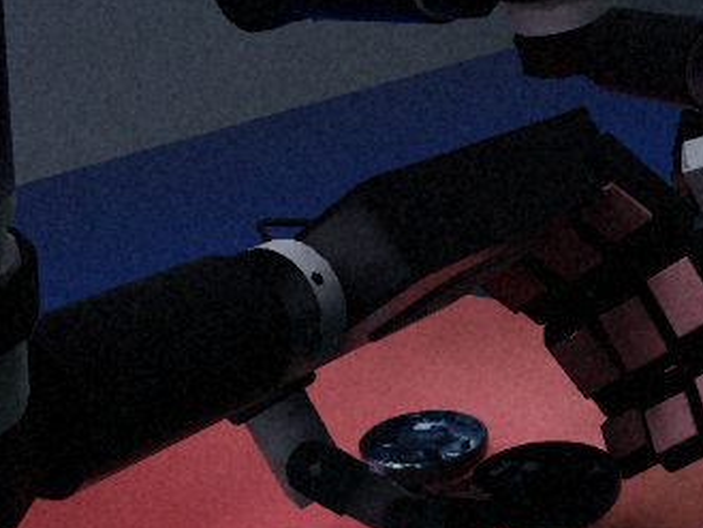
### Find the depth of pixel (x=496, y=479). A rough figure will do. Spell it out.
Sixty centimetres

### Judging from the image, how far is pixel (x=315, y=484) from pixel (x=556, y=71)? A rough figure will do. Spell it out.
Thirty-eight centimetres

### Tell me the distance between the camera and pixel (x=426, y=300). A rough figure will do. Spell it out.
Forty-nine centimetres

### Camera-to-pixel (x=686, y=133) range? A rough figure will do. Spell it out.
Sixty-seven centimetres

